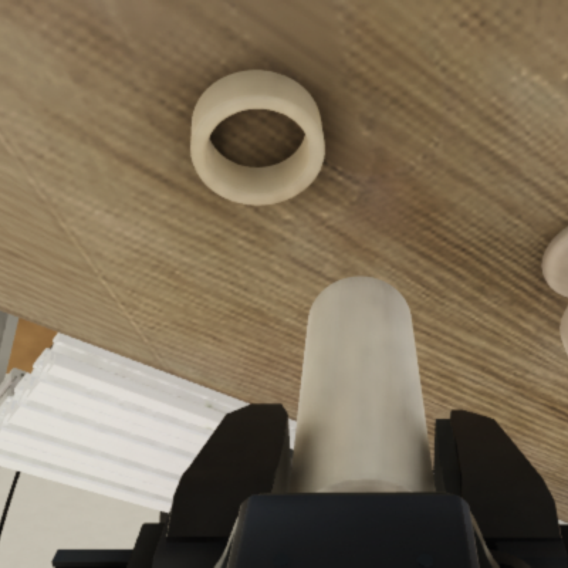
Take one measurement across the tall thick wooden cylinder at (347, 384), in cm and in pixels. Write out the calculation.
Actual size ≈ 2.8 cm
Opposite edges: (301, 384), (419, 384)
Apparent size = 419 - 301 = 118 px
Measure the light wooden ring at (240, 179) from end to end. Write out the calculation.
Actual size ≈ 4.4 cm
Opposite edges: (257, 69), (257, 205)
Apparent size = 205 - 69 = 136 px
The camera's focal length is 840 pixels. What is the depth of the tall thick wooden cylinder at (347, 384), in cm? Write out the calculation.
Depth = focal length * actual size / apparent size = 840 * 2.8 / 118 = 19.9 cm
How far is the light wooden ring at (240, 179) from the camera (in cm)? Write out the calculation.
Depth = focal length * actual size / apparent size = 840 * 4.4 / 136 = 27.2 cm
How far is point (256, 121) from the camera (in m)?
0.272
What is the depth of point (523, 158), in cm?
29.6
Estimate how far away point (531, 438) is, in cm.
41.8
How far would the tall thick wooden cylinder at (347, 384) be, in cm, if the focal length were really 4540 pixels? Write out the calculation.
Depth = focal length * actual size / apparent size = 4540 * 2.8 / 118 = 107.7 cm
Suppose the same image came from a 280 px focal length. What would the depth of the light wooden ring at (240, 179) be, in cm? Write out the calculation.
Depth = focal length * actual size / apparent size = 280 * 4.4 / 136 = 9.1 cm
